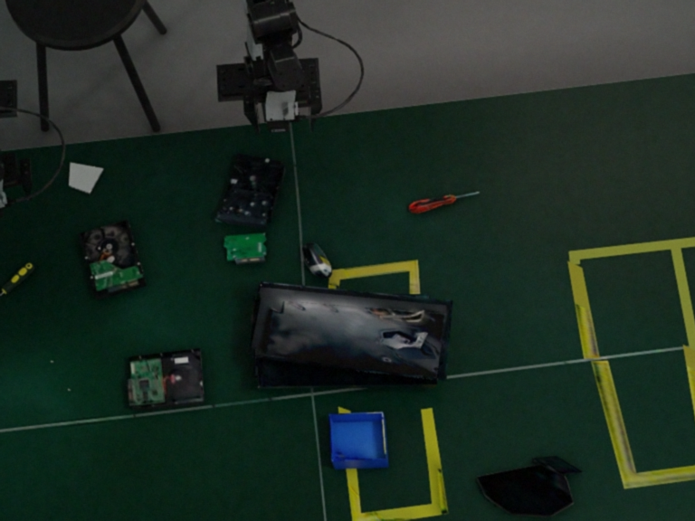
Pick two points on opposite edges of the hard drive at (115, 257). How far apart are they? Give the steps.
Real size ~ 10.1 cm
Edge pixels: (87, 266), (137, 252)
Size in pixels = sqrt((137 - 87)**2 + (266 - 252)**2) = 52 px
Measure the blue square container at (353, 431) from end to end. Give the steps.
Real size ~ 10.9 cm
Edge pixels: (330, 441), (386, 439)
Size in pixels = sqrt((386 - 330)**2 + (441 - 439)**2) = 56 px
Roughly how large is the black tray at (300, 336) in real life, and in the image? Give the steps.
Real size ~ 38.5 cm
Edge pixels: (251, 320), (449, 340)
Size in pixels = sqrt((449 - 251)**2 + (340 - 320)**2) = 199 px
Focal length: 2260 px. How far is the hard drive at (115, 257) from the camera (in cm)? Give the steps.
Distance from the camera = focal length * real size / size in pixels = 2260 * 10.1 / 52 = 439.0 cm
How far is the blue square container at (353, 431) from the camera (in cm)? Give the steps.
Distance from the camera = focal length * real size / size in pixels = 2260 * 10.9 / 56 = 439.9 cm
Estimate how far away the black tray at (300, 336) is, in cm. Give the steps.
Distance from the camera = focal length * real size / size in pixels = 2260 * 38.5 / 199 = 437.2 cm
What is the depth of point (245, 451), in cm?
433.1
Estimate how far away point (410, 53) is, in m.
5.529
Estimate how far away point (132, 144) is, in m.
4.594
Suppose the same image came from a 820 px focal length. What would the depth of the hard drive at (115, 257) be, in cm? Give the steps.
Distance from the camera = focal length * real size / size in pixels = 820 * 10.1 / 52 = 159.3 cm
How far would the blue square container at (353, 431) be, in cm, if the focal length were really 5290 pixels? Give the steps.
Distance from the camera = focal length * real size / size in pixels = 5290 * 10.9 / 56 = 1029.7 cm
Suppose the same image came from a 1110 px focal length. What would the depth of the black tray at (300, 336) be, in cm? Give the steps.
Distance from the camera = focal length * real size / size in pixels = 1110 * 38.5 / 199 = 214.7 cm
